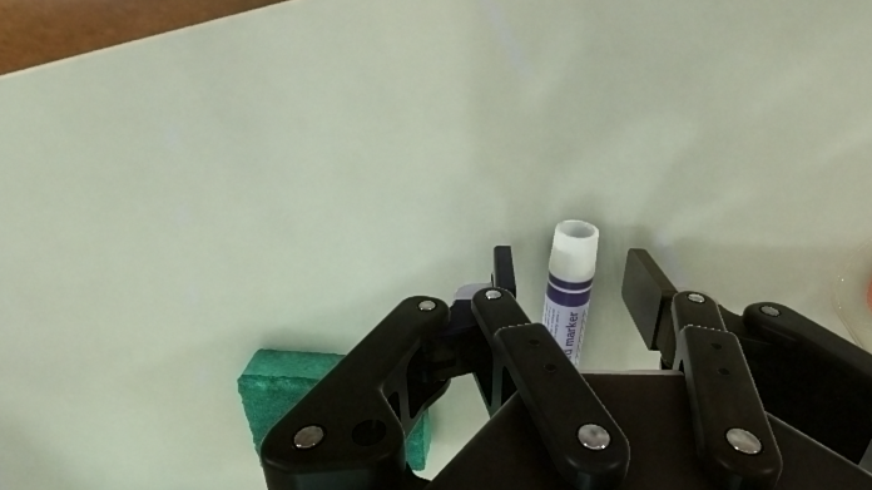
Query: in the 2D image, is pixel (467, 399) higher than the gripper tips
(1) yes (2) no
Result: (2) no
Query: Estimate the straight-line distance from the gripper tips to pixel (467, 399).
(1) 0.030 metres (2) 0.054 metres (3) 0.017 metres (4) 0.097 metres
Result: (4) 0.097 metres
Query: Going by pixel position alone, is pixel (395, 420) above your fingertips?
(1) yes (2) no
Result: (2) no
